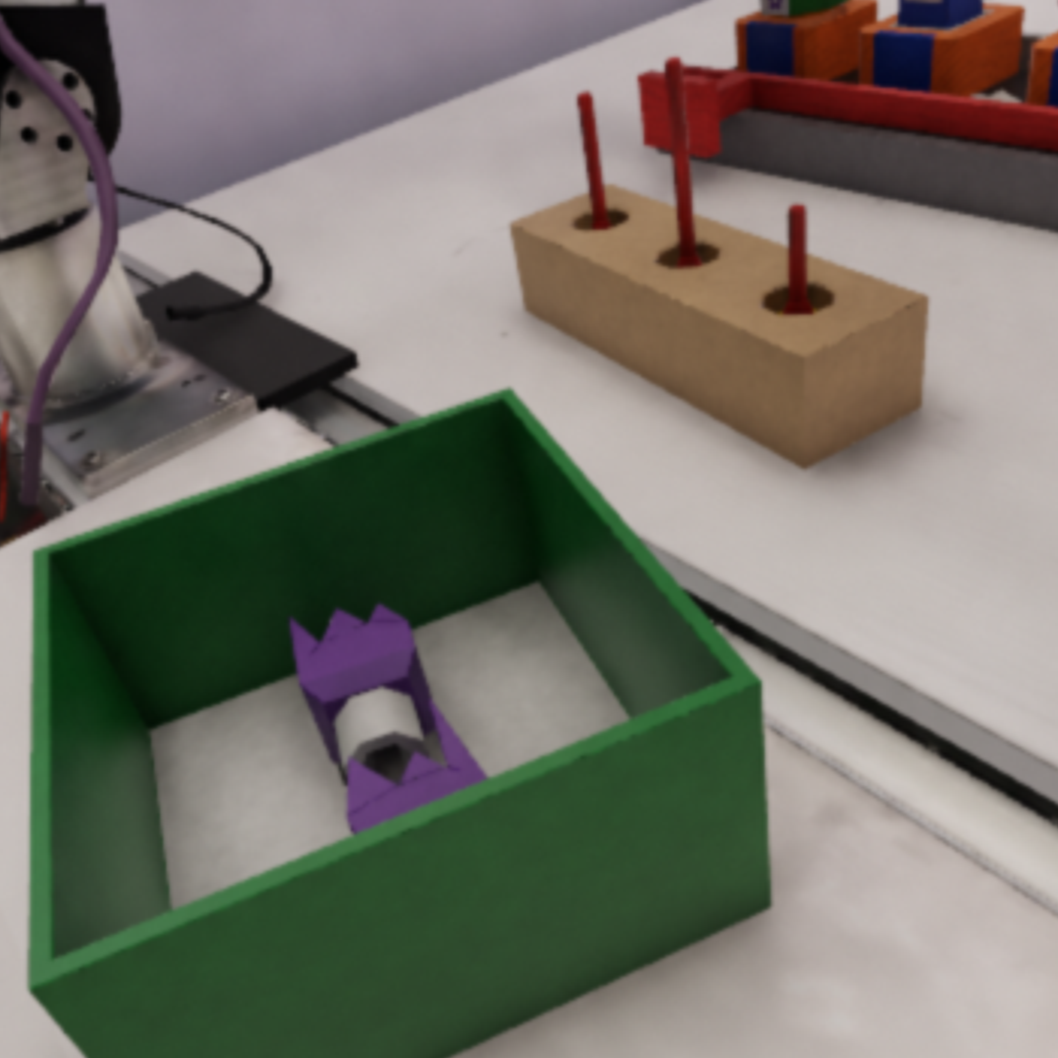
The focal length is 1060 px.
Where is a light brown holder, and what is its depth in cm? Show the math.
Pixel: (663, 327)
Edge pixels: (685, 401), (745, 232)
Span in the image = √((745 − 685)² + (401 − 232)²) = 179 px
Real span ≈ 7.4 cm
Depth = focal length × real span / span in the image = 1060 × 7.4 / 179 = 43.8 cm
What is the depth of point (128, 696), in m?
0.292
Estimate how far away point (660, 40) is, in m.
0.873
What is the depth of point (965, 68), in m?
0.535
